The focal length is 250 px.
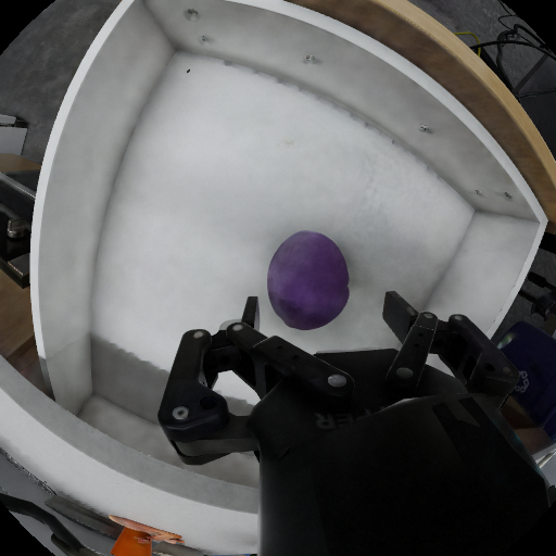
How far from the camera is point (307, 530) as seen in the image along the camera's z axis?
2.5 centimetres

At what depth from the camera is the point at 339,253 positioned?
18.5 cm

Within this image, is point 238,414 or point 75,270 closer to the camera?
point 75,270

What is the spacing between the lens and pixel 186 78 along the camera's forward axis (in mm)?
166

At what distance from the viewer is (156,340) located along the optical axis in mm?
259

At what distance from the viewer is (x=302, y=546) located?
0.073 feet

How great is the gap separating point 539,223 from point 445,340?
0.165m

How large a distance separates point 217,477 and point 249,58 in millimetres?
515

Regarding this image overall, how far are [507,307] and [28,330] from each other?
1.643 ft

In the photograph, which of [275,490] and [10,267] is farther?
[10,267]

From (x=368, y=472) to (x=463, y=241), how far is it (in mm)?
286

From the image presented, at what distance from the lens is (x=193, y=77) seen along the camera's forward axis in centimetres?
16.7

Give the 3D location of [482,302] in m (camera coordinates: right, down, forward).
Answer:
(0.192, 0.023, 0.173)

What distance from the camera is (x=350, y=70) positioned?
11.8 cm

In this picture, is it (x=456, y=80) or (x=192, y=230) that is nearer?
(x=456, y=80)

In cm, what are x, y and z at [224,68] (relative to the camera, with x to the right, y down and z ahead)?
(-5.0, -19.4, 16.5)

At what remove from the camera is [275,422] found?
6.4cm

